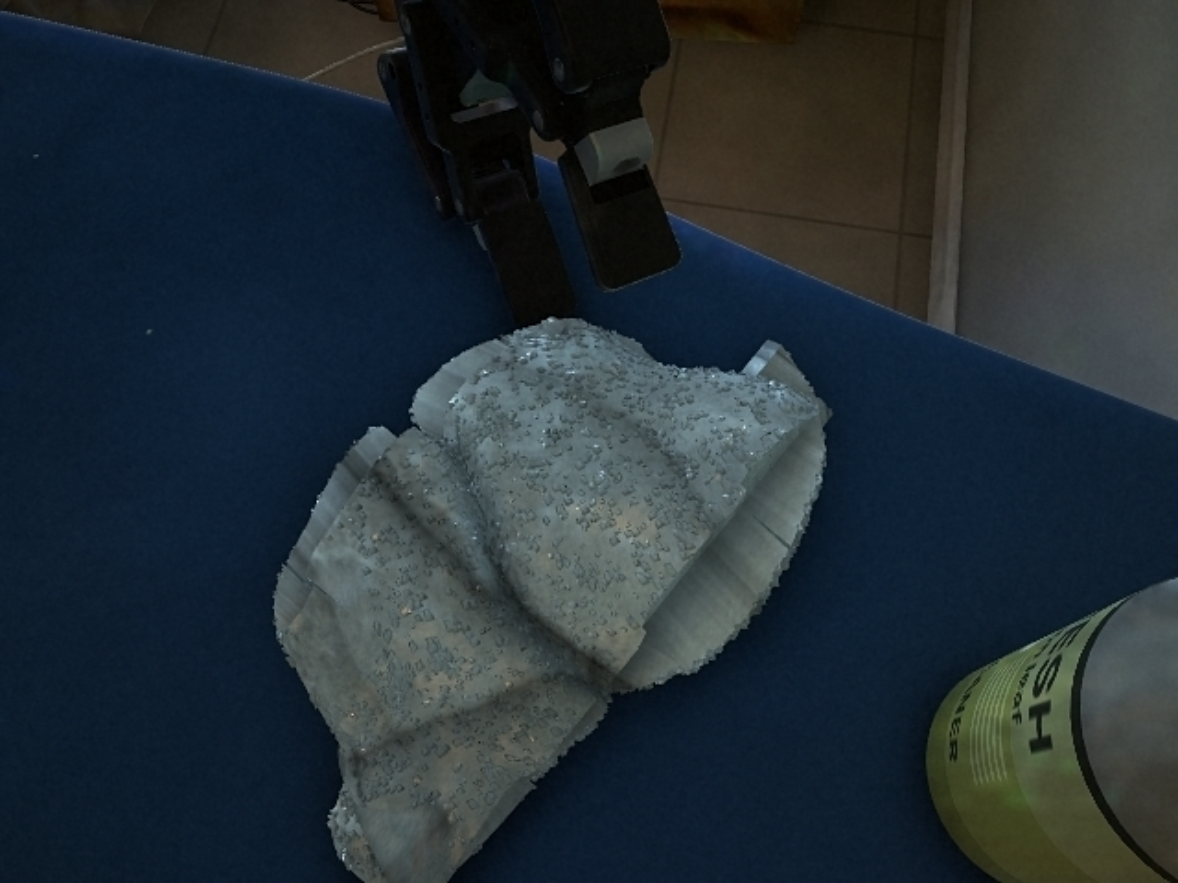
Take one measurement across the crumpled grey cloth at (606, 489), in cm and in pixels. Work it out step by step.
Actual size ≈ 16.4 cm
Edges: (326, 722), (780, 345)
Size in pixels = √((780 − 326)² + (722 − 345)²) = 590 px
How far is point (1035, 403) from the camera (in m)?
0.347
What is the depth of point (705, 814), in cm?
30.2
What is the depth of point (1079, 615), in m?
0.322
